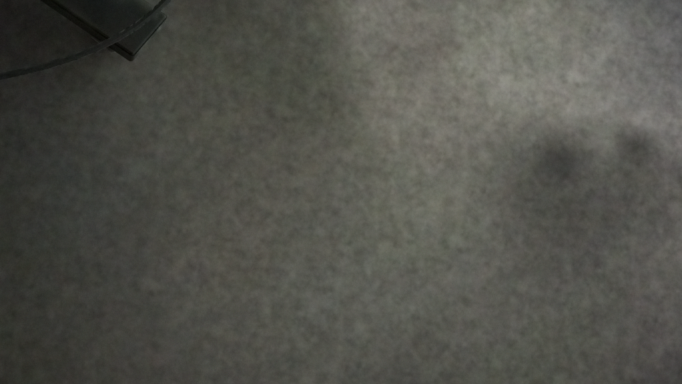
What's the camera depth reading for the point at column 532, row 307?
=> Close to 1.80 m.
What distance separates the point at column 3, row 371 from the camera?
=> 1.68 m.
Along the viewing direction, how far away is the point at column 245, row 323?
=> I'd estimate 1.74 m.
